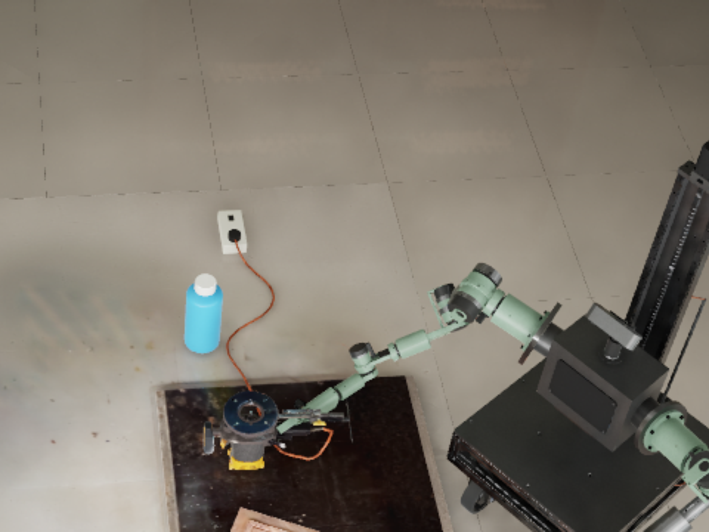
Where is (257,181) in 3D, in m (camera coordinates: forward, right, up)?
(5.484, -0.343, 0.301)

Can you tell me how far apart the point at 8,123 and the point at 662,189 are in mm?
2391

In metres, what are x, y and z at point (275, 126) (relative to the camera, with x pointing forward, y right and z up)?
(5.691, -0.291, 0.514)

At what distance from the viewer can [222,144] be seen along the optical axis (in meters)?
5.59

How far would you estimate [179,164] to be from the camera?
549.6cm

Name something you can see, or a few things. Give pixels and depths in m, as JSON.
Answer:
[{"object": "blue water flask", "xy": [203, 325], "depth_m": 4.807}]

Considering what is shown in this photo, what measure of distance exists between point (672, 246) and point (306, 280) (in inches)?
60.56

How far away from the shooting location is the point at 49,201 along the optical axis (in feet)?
17.39

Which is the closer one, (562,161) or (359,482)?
(359,482)

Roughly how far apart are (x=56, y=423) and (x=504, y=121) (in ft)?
7.03

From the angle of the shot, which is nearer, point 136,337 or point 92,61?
point 136,337

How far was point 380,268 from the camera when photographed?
17.254 ft

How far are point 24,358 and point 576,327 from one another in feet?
5.80

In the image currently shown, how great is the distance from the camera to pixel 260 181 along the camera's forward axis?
5486 mm

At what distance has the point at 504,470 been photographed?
167.85 inches

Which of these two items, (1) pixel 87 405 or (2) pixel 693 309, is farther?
(2) pixel 693 309

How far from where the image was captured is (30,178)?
5368 millimetres

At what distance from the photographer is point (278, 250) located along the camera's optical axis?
5.26 metres
